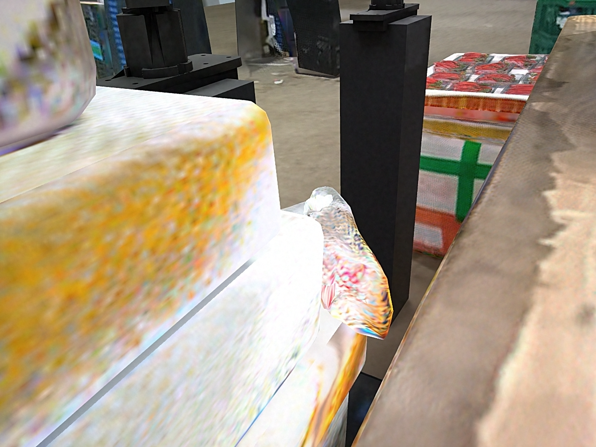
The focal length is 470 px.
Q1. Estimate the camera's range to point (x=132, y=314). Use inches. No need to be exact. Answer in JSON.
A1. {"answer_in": 4}

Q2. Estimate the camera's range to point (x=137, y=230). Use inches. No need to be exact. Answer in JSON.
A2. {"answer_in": 3}

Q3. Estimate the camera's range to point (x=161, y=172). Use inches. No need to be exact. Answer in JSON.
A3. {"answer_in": 4}

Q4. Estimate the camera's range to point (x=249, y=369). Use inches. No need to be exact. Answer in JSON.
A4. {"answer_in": 5}

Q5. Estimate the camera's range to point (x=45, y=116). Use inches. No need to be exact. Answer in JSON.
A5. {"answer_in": 4}

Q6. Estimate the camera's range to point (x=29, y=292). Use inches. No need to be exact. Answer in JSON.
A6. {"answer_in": 3}

